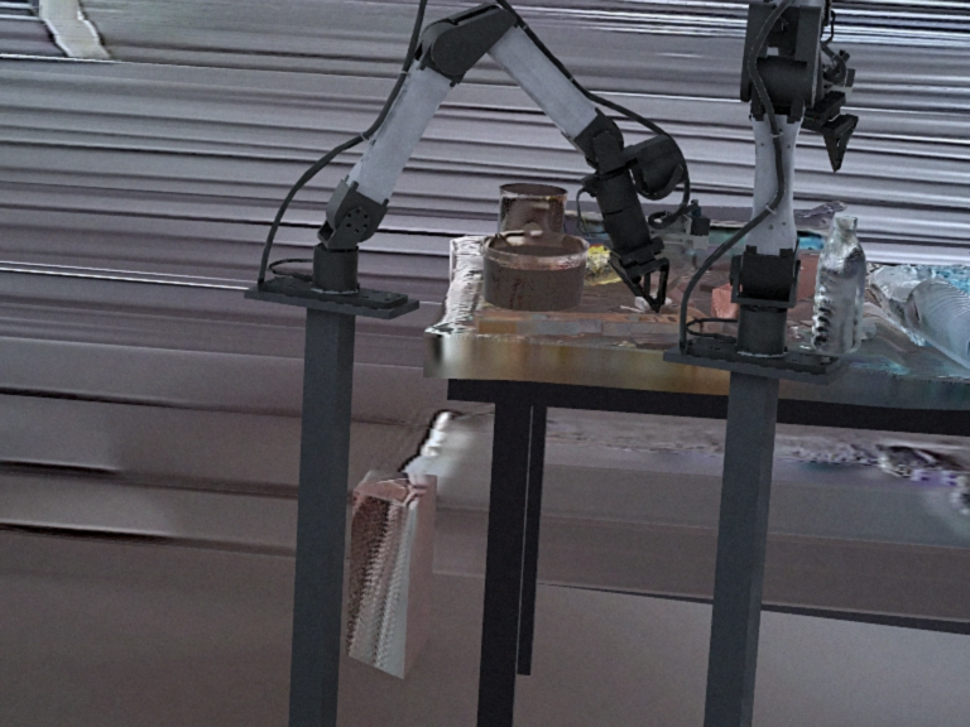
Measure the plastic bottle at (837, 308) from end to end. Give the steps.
Physical size ≈ 16.4 cm
Edge pixels: (834, 352), (845, 229)
Size in pixels = √((845 − 834)² + (352 − 229)²) = 123 px
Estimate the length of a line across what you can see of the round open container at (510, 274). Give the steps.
Physical size ≈ 14.2 cm
Edge pixels: (483, 268), (584, 273)
Size in pixels = √((584 − 483)² + (273 − 268)²) = 101 px
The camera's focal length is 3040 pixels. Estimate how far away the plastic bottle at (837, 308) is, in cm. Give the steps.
Distance = focal length × physical size / size in pixels = 3040 × 16.4 / 123 = 405.3 cm
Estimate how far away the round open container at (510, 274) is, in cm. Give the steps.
Distance = focal length × physical size / size in pixels = 3040 × 14.2 / 101 = 427.4 cm
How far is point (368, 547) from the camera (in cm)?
478.3
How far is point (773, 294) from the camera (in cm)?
392.8
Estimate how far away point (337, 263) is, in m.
4.143
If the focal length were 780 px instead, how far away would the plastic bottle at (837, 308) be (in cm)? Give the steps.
Distance = focal length × physical size / size in pixels = 780 × 16.4 / 123 = 104.0 cm
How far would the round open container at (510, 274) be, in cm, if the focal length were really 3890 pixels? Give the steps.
Distance = focal length × physical size / size in pixels = 3890 × 14.2 / 101 = 546.9 cm
